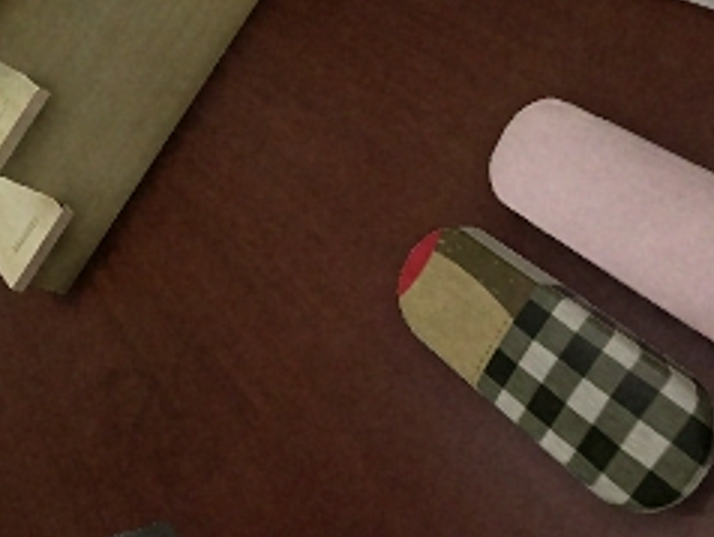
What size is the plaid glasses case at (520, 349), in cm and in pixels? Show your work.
True span ≈ 16.0 cm
Endpoints: (402, 267), (704, 476)
Apparent span = √((704 - 402)² + (476 - 267)²) = 367 px
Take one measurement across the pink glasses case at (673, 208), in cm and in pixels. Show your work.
True span ≈ 5.7 cm
Endpoints: (633, 290), (695, 165)
Apparent span = √((695 - 633)² + (290 - 165)²) = 140 px
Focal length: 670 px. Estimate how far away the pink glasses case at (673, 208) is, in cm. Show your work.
Depth = focal length · true span / apparent span = 670 · 5.7 / 140 = 27.3 cm
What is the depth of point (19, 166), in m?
0.460
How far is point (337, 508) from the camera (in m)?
0.351
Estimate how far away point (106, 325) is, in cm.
49.3
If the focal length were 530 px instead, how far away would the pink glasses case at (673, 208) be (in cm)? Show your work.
Depth = focal length · true span / apparent span = 530 · 5.7 / 140 = 21.6 cm
